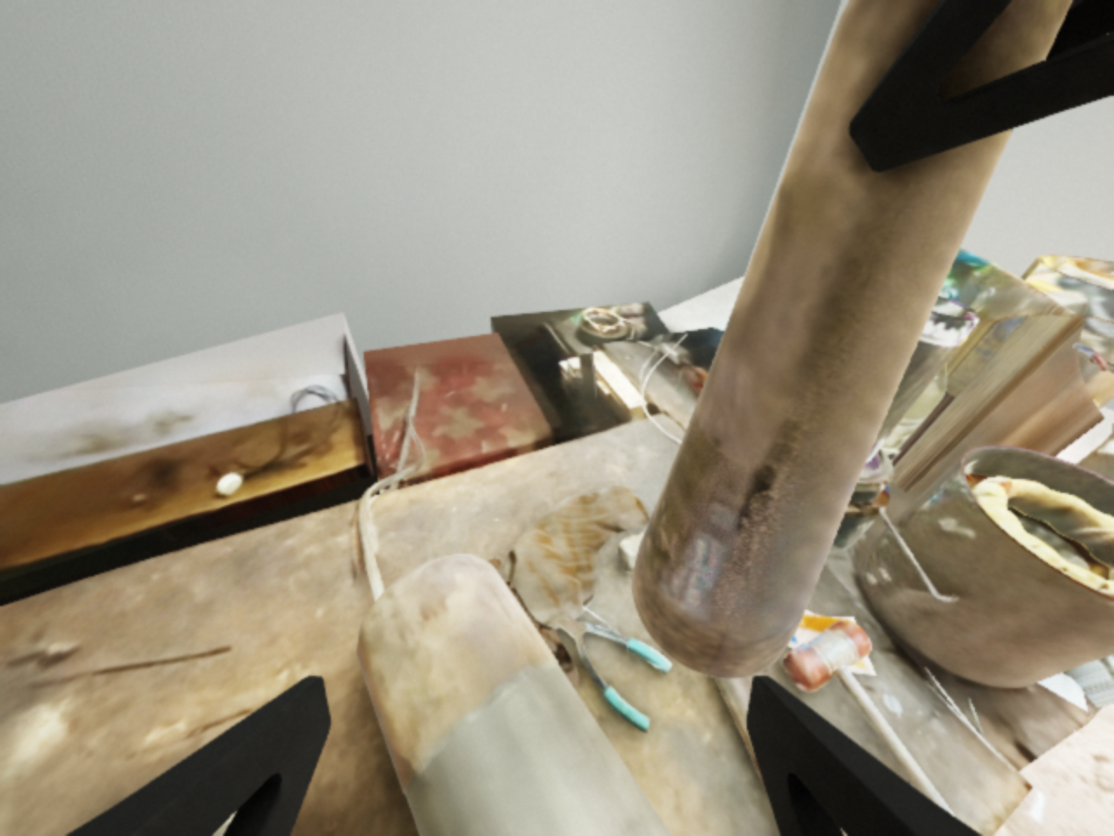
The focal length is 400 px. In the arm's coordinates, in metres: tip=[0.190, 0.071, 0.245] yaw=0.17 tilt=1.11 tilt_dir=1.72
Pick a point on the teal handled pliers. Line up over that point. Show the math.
Teal handled pliers: pixel (608, 694)
Spot straight below the gripper: (535, 805)
Error right in the image ≈ 0.065 m
Error up in the image ≈ 0.084 m
Image right, in the arm's axes = (cos(yaw), sin(yaw)) = (cos(0.17), sin(0.17)) = (0.986, 0.169)
Image up, in the arm's axes = (-sin(yaw), cos(yaw)) = (-0.169, 0.986)
Move = error right × image right + error up × image up = 0.065 × (0.986, 0.169) + 0.084 × (-0.169, 0.986) = (0.050, 0.094) m
Goal = tip + move = (0.190, 0.071) + (0.050, 0.094) = (0.240, 0.165) m
Length of the move = √(0.050² + 0.094²) = 0.106 m
Lined up already (within 0.02 m)? 0.106 ≥ 0.02, so no
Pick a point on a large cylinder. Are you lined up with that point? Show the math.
Large cylinder: pixel (449, 697)
Spot straight below the gripper: (535, 805)
Error right in the image ≈ -0.060 m
Error up in the image ≈ 0.052 m
Image right, in the arm's axes = (cos(yaw), sin(yaw)) = (cos(0.17), sin(0.17)) = (0.986, 0.169)
Image up, in the arm's axes = (-sin(yaw), cos(yaw)) = (-0.169, 0.986)
Move = error right × image right + error up × image up = -0.060 × (0.986, 0.169) + 0.052 × (-0.169, 0.986) = (-0.068, 0.041) m
Goal = tip + move = (0.190, 0.071) + (-0.068, 0.041) = (0.122, 0.112) m
Length of the move = √((-0.068)² + 0.041²) = 0.079 m
Lined up (within 0.02 m)? 0.079 ≥ 0.02, so no
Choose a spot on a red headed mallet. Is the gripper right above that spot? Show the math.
Red headed mallet: pixel (831, 660)
Spot straight below the gripper: (535, 805)
Error right in the image ≈ 0.277 m
Error up in the image ≈ 0.107 m
Image right, in the arm's axes = (cos(yaw), sin(yaw)) = (cos(0.17), sin(0.17)) = (0.986, 0.169)
Image up, in the arm's axes = (-sin(yaw), cos(yaw)) = (-0.169, 0.986)
Move = error right × image right + error up × image up = 0.277 × (0.986, 0.169) + 0.107 × (-0.169, 0.986) = (0.255, 0.152) m
Goal = tip + move = (0.190, 0.071) + (0.255, 0.152) = (0.445, 0.223) m
Length of the move = √(0.255² + 0.152²) = 0.297 m
Lined up (within 0.02 m)? 0.297 ≥ 0.02, so no
